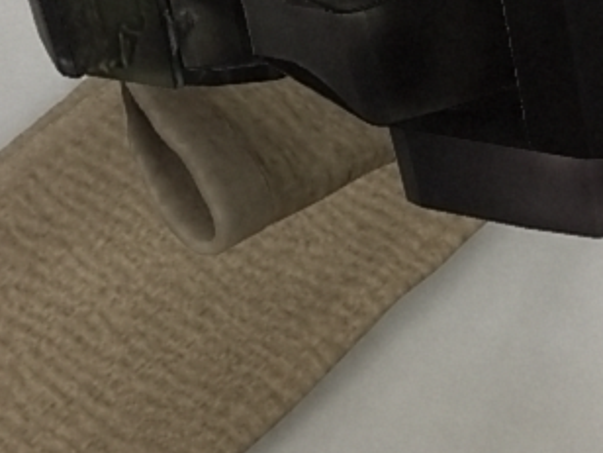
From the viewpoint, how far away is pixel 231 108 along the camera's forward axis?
1.135 feet

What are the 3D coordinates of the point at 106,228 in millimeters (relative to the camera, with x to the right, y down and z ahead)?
(-82, 1, 603)

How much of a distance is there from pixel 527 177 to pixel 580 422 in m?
0.420

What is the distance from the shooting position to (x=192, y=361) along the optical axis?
58.7cm

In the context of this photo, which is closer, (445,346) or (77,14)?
(77,14)

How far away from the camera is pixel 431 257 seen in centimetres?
61.8

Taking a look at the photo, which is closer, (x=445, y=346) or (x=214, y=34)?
(x=214, y=34)

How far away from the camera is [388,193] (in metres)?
0.633

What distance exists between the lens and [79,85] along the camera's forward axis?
2.083 feet

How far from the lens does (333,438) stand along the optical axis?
0.591 m

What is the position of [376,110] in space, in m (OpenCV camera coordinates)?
(0.011, -0.017, 0.216)

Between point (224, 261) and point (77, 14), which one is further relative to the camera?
point (224, 261)

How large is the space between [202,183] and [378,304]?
0.930 feet

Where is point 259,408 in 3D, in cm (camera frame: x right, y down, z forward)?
(-1.7, 7.3, 57.8)

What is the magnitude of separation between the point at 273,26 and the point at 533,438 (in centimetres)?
39.3

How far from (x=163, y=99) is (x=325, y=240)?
0.289 meters

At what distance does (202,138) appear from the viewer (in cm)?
33.3

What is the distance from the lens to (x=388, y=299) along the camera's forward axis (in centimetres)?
60.6

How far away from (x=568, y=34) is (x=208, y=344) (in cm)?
40.8

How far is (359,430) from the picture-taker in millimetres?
594

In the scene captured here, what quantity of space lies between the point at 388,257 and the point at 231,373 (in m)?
0.084
